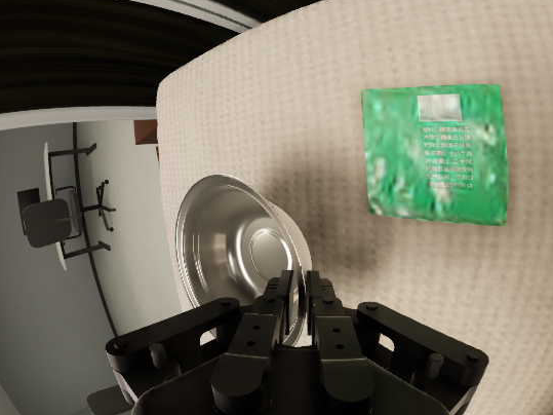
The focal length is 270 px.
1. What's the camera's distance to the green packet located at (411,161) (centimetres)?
15.3 centimetres
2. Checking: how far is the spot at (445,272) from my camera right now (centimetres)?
15.6 centimetres
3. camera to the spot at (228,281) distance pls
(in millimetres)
221 millimetres
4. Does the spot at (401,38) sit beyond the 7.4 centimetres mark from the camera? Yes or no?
yes
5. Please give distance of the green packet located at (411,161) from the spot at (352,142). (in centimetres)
4.8 centimetres
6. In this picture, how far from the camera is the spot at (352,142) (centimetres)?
18.6 centimetres
